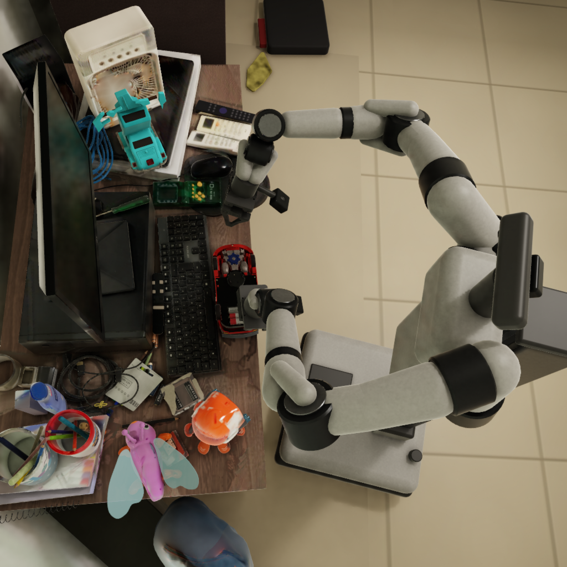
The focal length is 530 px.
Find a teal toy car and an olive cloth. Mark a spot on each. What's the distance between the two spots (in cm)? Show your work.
Teal toy car: pixel (142, 159), depth ≈ 135.7 cm
Olive cloth: pixel (260, 72), depth ≈ 257.1 cm
Gap in the image plane ≈ 74.1 cm
Depth gap = 257.1 - 135.7 = 121.4 cm
Total distance = sqrt(gap in the image plane^2 + depth gap^2) = sqrt(74.1^2 + 121.4^2) = 142.2 cm
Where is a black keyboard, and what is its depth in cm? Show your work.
Position in the image: (185, 318)
Edges: (179, 215), (194, 374)
Span in the image = sqrt((194 - 179)^2 + (374 - 215)^2) = 160 px
True span ≈ 42.1 cm
Depth = focal length * true span / span in the image = 530 * 42.1 / 160 = 139.5 cm
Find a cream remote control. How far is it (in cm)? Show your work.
Position in the image: (238, 128)
Edges: (198, 123), (249, 134)
Span in the image = sqrt((249 - 198)^2 + (134 - 123)^2) = 52 px
True span ≈ 14.9 cm
Depth = focal length * true span / span in the image = 530 * 14.9 / 52 = 151.9 cm
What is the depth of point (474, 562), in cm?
186.1
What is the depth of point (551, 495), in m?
1.970
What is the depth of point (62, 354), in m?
1.268
